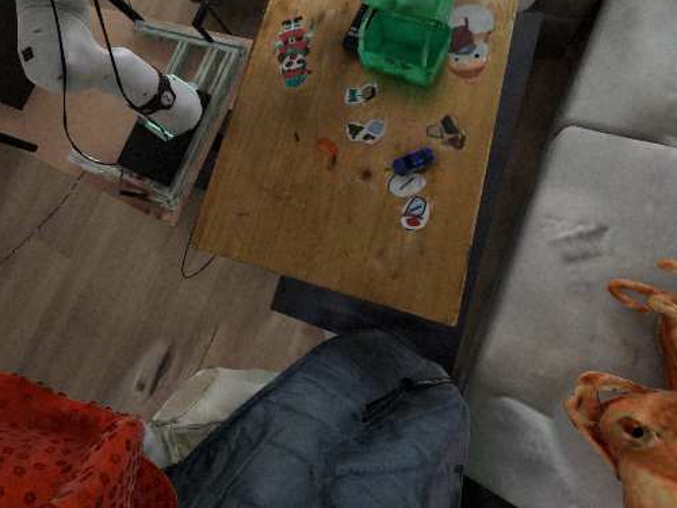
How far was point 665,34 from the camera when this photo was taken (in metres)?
0.863

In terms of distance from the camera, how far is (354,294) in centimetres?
54.3

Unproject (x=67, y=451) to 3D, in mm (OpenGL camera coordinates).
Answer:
(-124, -86, -160)

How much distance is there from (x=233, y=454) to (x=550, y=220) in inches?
38.10

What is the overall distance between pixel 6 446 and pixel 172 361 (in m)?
1.811

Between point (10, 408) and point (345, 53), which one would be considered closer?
point (10, 408)

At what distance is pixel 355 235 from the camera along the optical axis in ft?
1.792

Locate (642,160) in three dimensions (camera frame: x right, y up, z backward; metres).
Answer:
(0.836, 0.274, -0.876)

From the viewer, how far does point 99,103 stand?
39.93 inches

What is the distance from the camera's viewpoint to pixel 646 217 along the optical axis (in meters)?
0.870

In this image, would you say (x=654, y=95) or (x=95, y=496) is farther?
(x=654, y=95)

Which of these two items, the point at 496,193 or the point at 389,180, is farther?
the point at 496,193

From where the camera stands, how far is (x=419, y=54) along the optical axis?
1.728 ft

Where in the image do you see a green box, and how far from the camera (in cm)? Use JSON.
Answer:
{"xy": [408, 57], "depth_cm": 53.2}

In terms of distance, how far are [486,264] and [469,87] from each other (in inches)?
39.13

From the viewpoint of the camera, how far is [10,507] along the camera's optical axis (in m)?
0.125

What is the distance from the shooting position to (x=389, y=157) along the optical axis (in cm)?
53.6

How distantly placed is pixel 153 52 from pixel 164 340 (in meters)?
1.401
